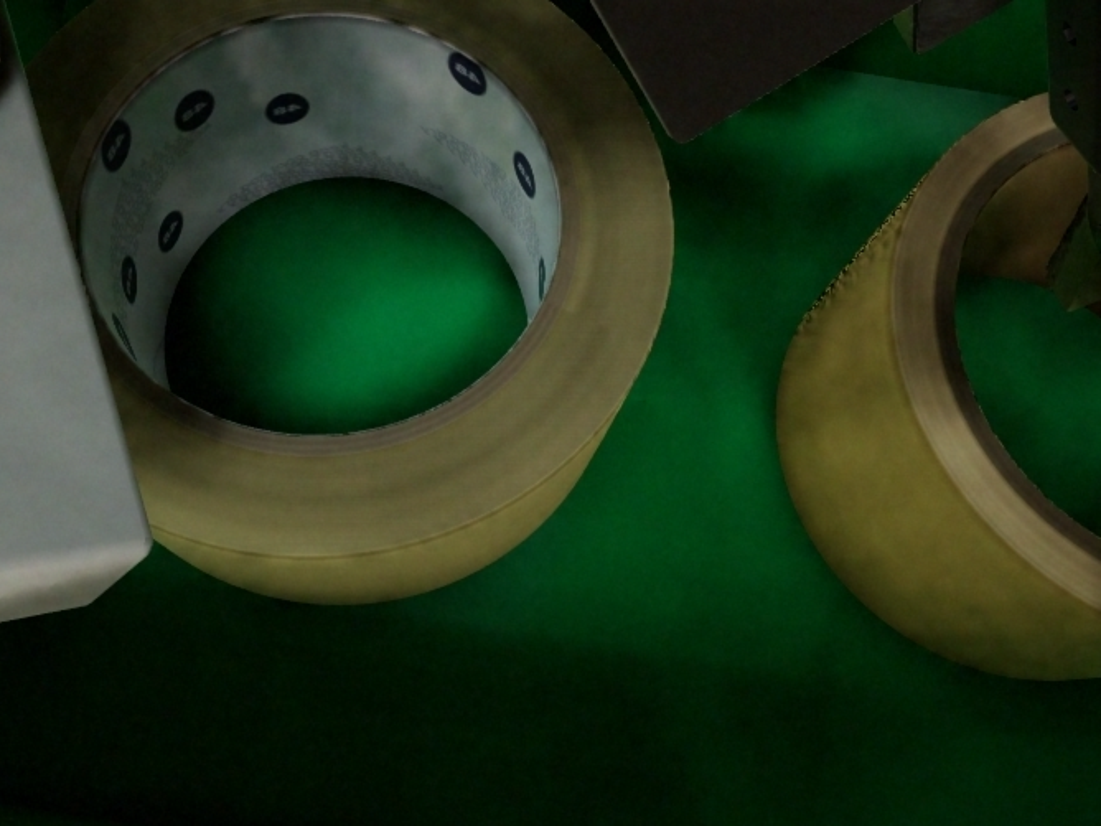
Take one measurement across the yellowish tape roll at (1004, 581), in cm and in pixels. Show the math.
Physical size ~ 8.7 cm
Edge pixels: (927, 173), (944, 657)
Apparent size = sqrt((944 - 927)**2 + (657 - 173)**2) = 484 px
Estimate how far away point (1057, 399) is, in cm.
19.4
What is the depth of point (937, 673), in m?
0.177
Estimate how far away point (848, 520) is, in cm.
16.6
